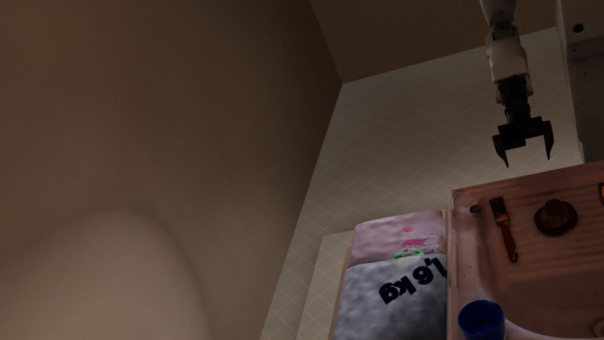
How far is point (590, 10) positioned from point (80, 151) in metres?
1.577

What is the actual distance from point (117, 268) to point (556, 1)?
5.209 feet

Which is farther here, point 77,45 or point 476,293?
point 77,45

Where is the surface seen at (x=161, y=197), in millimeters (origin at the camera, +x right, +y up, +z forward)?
(-539, -109, 2294)

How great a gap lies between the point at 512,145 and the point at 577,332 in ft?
1.644

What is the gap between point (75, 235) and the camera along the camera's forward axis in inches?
73.15

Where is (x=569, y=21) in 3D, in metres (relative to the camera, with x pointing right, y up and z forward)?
(0.672, 0.374, 1.414)

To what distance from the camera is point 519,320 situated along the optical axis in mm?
1398

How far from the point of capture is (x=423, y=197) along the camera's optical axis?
3.129 metres

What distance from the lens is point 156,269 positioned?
2169mm

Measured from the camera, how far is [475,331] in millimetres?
1210

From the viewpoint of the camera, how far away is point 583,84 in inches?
61.23

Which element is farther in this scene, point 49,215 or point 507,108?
point 49,215

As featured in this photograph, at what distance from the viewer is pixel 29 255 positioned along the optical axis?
5.532 ft

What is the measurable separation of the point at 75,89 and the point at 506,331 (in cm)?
156.4

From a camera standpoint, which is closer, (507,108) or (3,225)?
(507,108)

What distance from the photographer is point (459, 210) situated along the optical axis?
1.572m

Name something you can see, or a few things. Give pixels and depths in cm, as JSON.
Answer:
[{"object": "red cone filter", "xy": [557, 214], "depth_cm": 140.4}, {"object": "paintbrush", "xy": [502, 221], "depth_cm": 151.5}]
